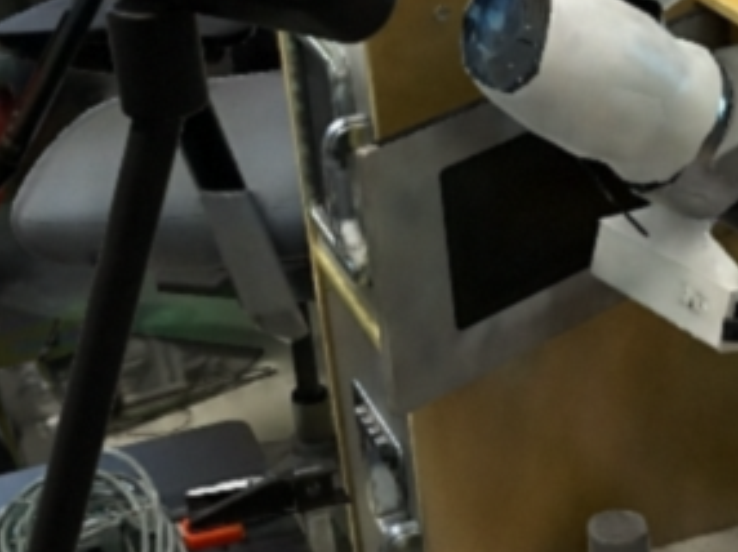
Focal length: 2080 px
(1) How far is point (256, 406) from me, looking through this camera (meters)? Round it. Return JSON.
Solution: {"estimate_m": 3.1}
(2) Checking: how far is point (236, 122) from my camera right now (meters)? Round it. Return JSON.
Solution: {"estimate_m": 2.4}
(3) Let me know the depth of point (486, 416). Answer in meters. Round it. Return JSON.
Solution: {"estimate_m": 1.5}
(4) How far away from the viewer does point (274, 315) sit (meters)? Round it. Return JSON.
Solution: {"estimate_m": 2.2}
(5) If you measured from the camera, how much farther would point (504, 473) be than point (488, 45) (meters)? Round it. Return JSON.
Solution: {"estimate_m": 0.4}
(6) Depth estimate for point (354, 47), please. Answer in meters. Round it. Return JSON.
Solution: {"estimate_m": 1.4}
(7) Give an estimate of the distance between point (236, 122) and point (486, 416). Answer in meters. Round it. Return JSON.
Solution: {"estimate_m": 1.1}
